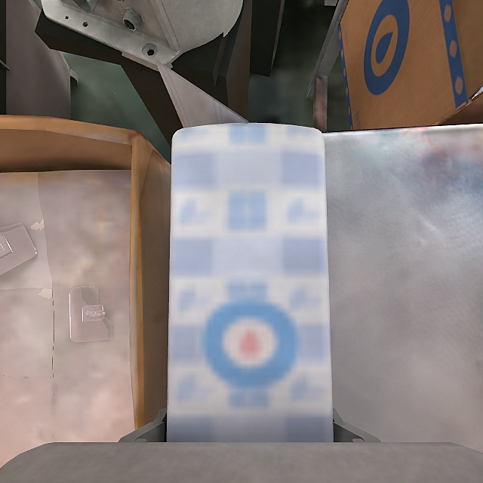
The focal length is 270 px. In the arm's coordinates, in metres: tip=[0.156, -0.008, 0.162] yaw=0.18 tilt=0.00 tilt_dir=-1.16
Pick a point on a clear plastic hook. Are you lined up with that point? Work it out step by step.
Clear plastic hook: pixel (93, 328)
Spot straight below the gripper: (245, 353)
Error right in the image ~ -0.161 m
Error up in the image ~ 0.028 m
Image right, in the arm's axes = (cos(yaw), sin(yaw)) = (cos(0.18), sin(0.18)) = (0.984, 0.179)
Image up, in the arm's axes = (-sin(yaw), cos(yaw)) = (-0.179, 0.984)
Move = error right * image right + error up * image up = -0.161 * (0.984, 0.179) + 0.028 * (-0.179, 0.984) = (-0.163, -0.001) m
Target = tip + move = (0.156, -0.008) + (-0.163, -0.001) = (-0.007, -0.009) m
Distance to move = sqrt((-0.163)**2 + (-0.001)**2) = 0.163 m
Lined up (within 0.02 m)? 0.163 >= 0.02, so no
